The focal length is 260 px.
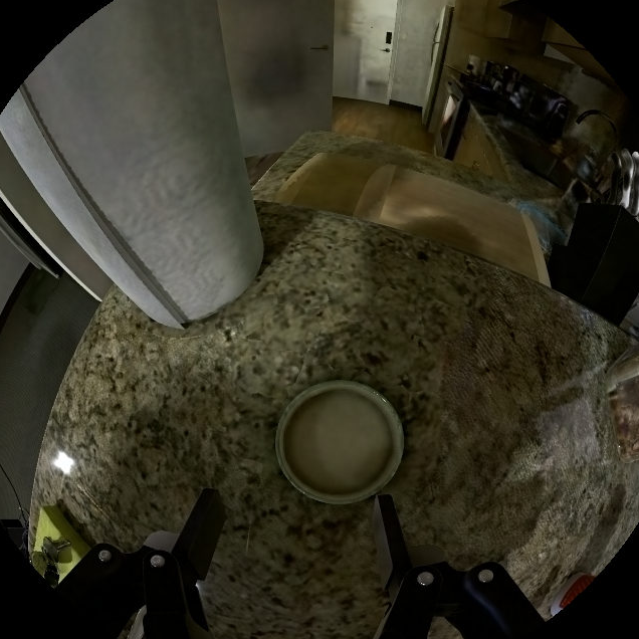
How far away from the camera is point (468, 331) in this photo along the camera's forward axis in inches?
7.23

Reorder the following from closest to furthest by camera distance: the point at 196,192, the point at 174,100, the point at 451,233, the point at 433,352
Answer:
the point at 174,100
the point at 196,192
the point at 433,352
the point at 451,233

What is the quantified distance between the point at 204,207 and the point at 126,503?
21.2cm

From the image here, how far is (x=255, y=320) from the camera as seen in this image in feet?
0.619

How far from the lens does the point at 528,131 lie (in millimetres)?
829

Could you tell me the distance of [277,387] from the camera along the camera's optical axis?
0.166 metres

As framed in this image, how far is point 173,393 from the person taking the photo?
0.532 feet

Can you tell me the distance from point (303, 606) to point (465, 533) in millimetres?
118

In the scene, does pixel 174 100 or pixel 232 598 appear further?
pixel 232 598

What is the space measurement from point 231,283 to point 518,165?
3.021 feet

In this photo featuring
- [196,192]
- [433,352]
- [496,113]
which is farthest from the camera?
[496,113]

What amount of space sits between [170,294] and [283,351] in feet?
0.285

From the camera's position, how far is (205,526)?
0.226ft

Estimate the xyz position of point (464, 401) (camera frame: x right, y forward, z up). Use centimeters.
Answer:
(10.3, 15.9, -5.8)

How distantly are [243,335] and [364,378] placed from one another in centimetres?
9.0

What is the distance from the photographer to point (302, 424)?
153mm

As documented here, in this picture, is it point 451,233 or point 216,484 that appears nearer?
point 216,484

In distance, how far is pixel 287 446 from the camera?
147 mm

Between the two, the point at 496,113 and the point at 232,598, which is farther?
the point at 496,113

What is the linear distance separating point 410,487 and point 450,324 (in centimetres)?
12.4

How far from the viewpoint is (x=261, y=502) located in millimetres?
131

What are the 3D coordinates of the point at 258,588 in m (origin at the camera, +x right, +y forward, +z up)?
(-0.039, 0.101, -0.174)

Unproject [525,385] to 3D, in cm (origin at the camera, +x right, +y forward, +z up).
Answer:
(16.8, 16.1, -5.4)
